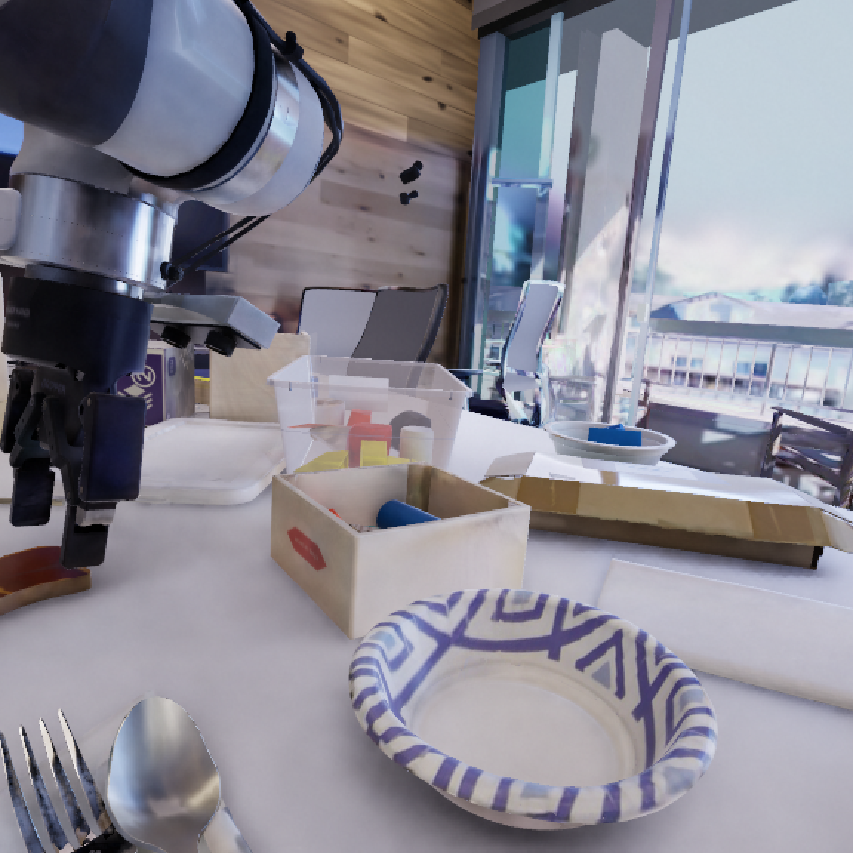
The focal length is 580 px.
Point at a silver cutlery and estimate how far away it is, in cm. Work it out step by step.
Pixel: (151, 803)
Endpoints: (108, 767), (222, 783)
Apparent span = √((222 − 108)² + (783 − 767)²) = 115 px
True span ≈ 4.0 cm
Distance = focal length × true span ÷ apparent span = 580 × 4.0 ÷ 115 = 20.2 cm
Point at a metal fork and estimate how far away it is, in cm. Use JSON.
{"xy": [83, 833], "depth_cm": 19.4}
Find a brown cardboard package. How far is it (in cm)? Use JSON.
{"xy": [593, 499], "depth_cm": 49.5}
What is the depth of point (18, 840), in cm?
19.2
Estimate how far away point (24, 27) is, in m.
0.208
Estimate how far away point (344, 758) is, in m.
0.241
